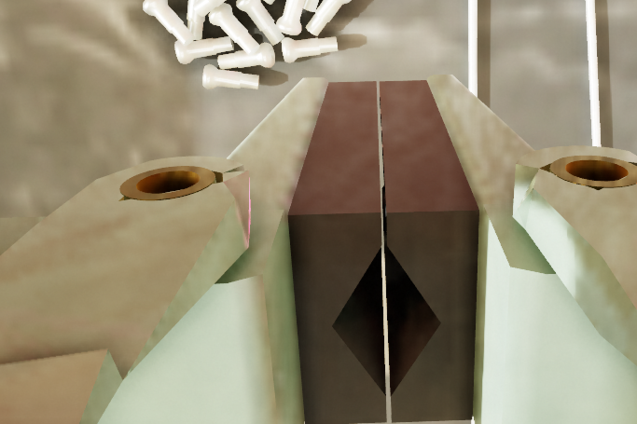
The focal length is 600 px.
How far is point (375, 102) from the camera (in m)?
0.082
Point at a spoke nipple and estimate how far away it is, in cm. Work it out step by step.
Location: (262, 55)
Edges: (218, 56), (274, 54)
Span in the image = sqrt((274 - 218)**2 + (56 - 54)**2) = 56 px
Real span ~ 1.4 cm
Distance = focal length * real span / span in the image = 600 * 1.4 / 56 = 15.0 cm
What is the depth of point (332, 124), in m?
0.072
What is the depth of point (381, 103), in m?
0.081
